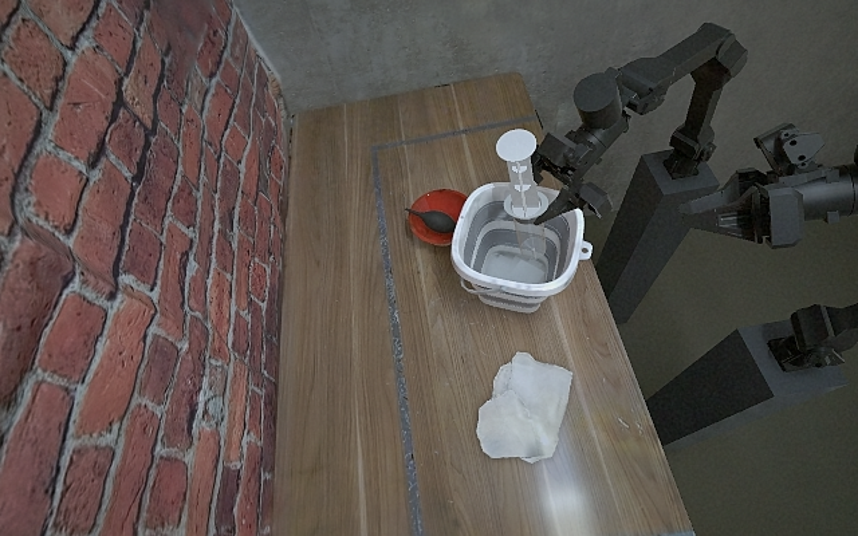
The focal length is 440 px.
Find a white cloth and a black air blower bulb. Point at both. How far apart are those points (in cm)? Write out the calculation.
White cloth: pixel (518, 402), depth ≈ 84.7 cm
Black air blower bulb: pixel (435, 219), depth ≈ 104.6 cm
Difference across the image ≈ 41.1 cm
Depth difference = 104.6 − 84.7 = 19.9 cm
Total distance = √(difference across the image² + depth difference²) = √(41.1² + 19.9²) = 45.7 cm
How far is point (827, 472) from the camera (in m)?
1.471
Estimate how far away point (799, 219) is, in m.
0.429
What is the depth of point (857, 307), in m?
0.696
